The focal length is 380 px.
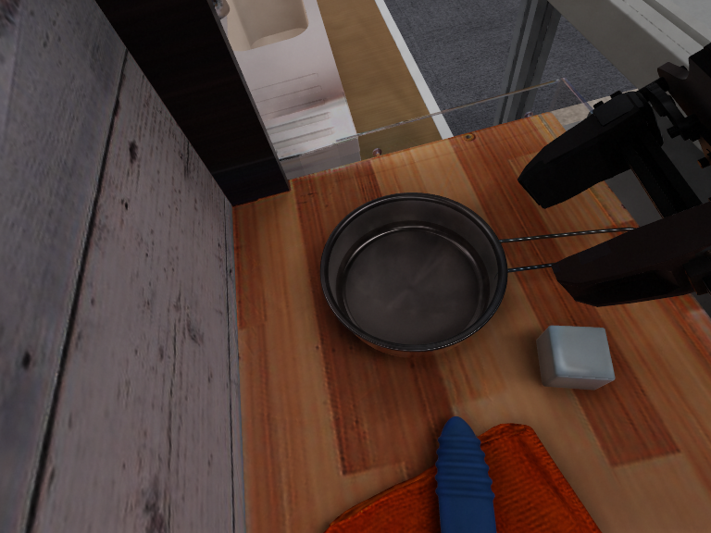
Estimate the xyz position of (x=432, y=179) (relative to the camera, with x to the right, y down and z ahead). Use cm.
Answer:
(5.4, -6.2, 26.7)

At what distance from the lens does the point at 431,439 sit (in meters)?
0.187

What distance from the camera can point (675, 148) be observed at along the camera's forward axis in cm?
47.0

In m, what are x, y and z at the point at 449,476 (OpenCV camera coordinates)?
(0.040, 0.090, 0.162)

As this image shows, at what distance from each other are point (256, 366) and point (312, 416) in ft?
0.145

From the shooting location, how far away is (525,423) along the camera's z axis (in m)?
0.185

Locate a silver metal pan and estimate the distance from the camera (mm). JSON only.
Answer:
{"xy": [379, 268], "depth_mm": 236}

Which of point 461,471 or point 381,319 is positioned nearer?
point 461,471

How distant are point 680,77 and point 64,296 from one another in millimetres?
216

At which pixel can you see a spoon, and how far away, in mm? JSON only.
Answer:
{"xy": [458, 461], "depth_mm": 166}

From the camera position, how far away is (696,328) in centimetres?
19.6

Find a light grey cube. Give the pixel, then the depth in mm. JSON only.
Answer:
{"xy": [556, 345], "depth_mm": 178}

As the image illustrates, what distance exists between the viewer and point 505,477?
169 millimetres

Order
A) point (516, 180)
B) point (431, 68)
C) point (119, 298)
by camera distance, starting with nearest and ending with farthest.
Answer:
point (119, 298) → point (516, 180) → point (431, 68)

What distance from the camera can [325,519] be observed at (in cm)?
17.6

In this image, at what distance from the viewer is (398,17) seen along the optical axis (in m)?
1.332

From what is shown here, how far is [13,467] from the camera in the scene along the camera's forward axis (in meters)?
0.079

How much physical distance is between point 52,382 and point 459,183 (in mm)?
241
